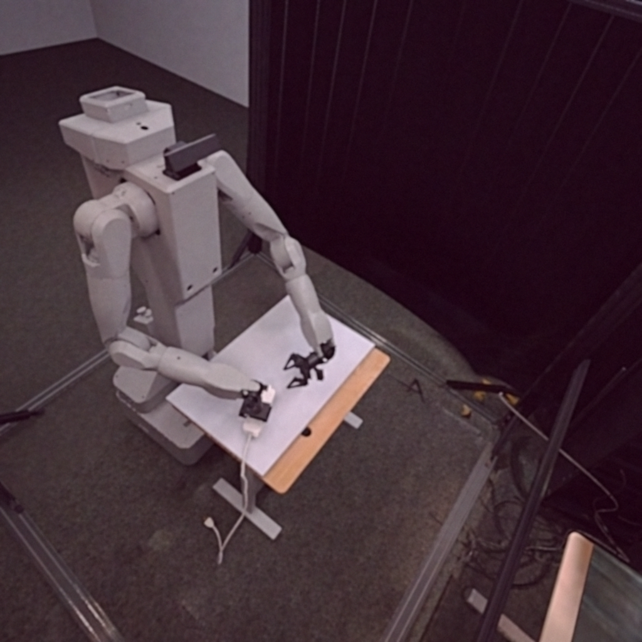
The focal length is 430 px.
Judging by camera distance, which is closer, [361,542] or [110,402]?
[361,542]

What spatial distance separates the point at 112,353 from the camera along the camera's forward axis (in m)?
1.377

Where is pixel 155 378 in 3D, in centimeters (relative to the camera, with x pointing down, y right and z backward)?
(26.8, -77.2, -201.2)

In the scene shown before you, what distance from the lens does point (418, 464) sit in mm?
2346

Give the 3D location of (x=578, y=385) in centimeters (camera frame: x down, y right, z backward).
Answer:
(28.7, 113.7, -190.1)

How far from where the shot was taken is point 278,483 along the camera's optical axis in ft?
5.101

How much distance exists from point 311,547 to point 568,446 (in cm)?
144.2

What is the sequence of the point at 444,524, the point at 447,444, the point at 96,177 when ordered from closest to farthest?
1. the point at 96,177
2. the point at 444,524
3. the point at 447,444

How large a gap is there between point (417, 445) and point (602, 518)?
0.958 m

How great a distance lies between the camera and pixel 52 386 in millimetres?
2349

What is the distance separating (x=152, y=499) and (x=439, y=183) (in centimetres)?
228.7

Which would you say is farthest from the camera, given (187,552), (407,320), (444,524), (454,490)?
(407,320)

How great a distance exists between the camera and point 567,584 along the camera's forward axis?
1359mm

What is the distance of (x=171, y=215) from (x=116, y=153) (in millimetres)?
211

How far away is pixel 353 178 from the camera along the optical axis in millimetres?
2867

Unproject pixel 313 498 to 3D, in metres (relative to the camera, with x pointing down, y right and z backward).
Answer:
(0.888, -0.039, -2.151)

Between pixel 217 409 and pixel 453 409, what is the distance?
1532 millimetres

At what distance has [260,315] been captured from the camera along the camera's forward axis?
9.562ft

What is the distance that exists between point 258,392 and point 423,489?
49.61 inches

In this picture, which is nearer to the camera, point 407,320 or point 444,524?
point 444,524

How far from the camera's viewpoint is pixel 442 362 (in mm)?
2844

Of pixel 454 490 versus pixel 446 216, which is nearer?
pixel 454 490

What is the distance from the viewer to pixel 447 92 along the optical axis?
2.236 m
